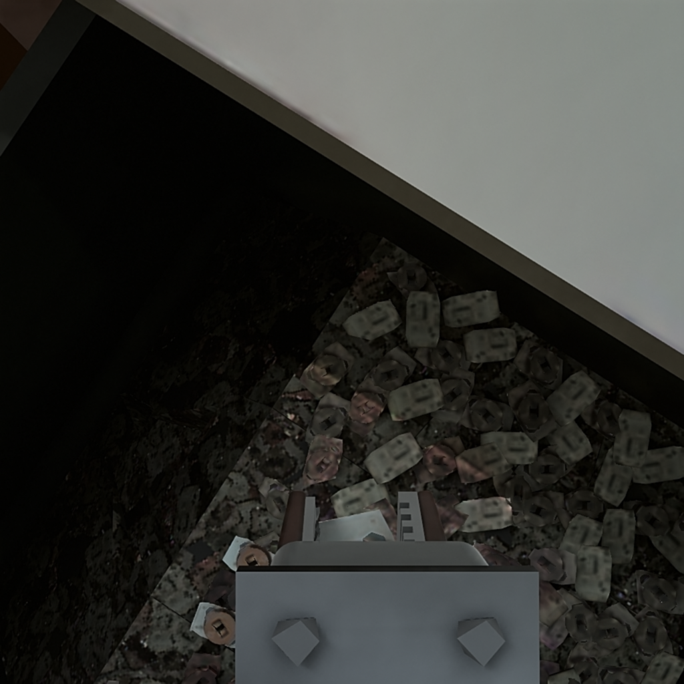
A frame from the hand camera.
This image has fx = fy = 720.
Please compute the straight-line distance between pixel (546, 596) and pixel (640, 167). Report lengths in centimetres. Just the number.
30.1

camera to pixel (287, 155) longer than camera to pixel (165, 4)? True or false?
True.

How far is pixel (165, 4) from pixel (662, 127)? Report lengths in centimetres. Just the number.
10.5

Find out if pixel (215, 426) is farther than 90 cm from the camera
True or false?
False.

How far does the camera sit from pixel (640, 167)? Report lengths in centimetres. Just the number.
14.7

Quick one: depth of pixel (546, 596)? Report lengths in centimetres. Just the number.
38.9

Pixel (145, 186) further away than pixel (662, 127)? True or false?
True.

